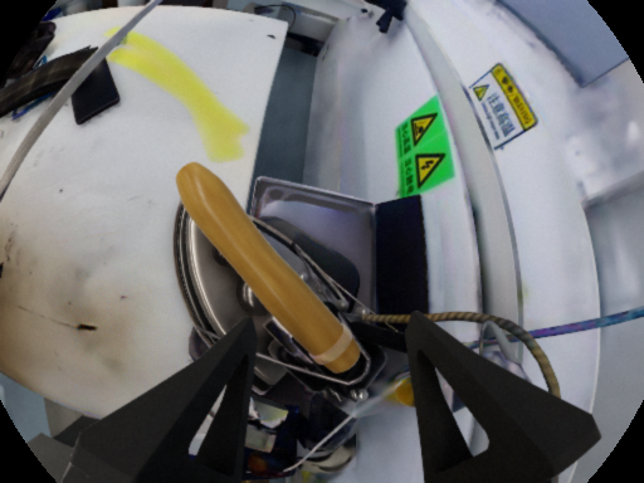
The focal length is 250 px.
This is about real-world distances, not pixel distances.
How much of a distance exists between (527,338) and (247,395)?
0.467 ft

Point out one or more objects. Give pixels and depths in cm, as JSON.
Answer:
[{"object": "braided cord", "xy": [545, 366], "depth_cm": 8.1}, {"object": "steam iron", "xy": [262, 281], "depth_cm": 14.7}]

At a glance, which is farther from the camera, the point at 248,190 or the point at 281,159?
the point at 281,159

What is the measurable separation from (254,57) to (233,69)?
0.197 feet

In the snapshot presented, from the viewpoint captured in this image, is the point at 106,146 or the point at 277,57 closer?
the point at 106,146

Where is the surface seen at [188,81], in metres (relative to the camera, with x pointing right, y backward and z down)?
(-0.207, -0.286, -0.248)

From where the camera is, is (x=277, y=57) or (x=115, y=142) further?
(x=277, y=57)

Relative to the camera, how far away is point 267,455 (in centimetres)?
36.7

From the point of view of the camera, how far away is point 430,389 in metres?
0.071

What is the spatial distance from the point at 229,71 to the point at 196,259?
1.056 ft

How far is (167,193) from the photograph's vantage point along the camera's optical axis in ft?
0.797

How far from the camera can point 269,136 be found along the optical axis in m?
1.206

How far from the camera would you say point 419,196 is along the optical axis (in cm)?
29.8

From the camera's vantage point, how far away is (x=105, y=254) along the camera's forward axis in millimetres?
196

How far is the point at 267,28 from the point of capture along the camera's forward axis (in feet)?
1.275

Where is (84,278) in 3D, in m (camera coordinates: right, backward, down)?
(-0.259, -0.179, 0.040)

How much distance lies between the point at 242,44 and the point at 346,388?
548 mm

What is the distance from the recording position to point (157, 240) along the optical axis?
0.745 ft
